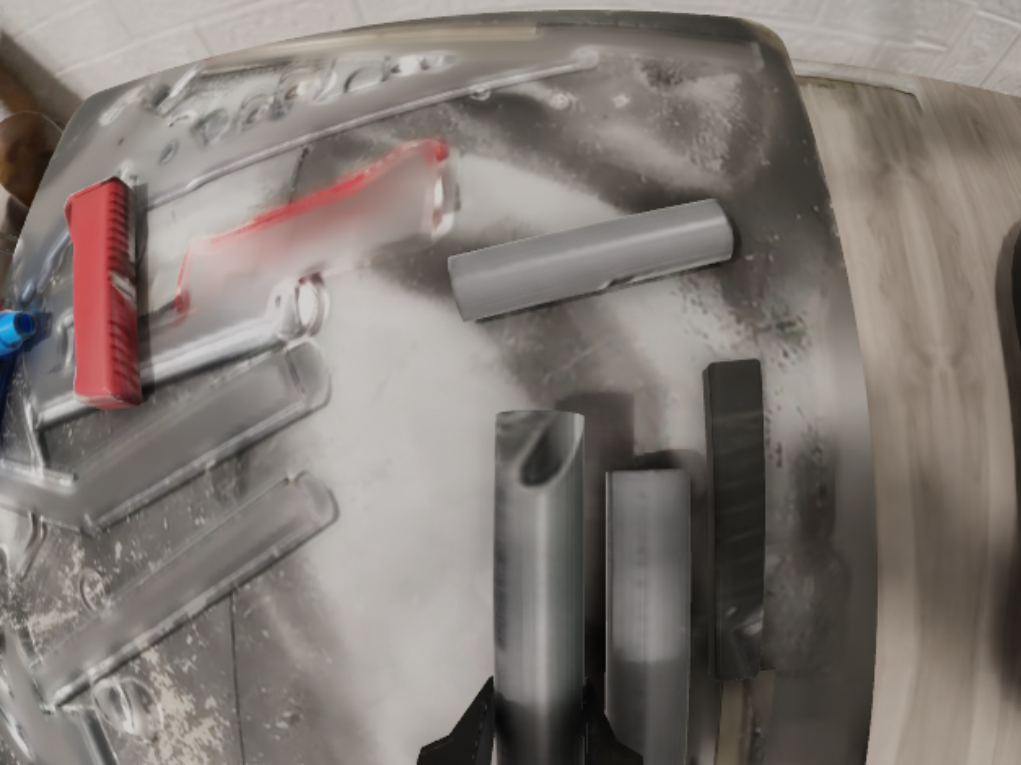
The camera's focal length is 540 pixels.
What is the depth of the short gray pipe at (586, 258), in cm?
17.1
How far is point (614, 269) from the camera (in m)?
0.166
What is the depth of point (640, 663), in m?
0.121
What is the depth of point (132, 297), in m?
0.179
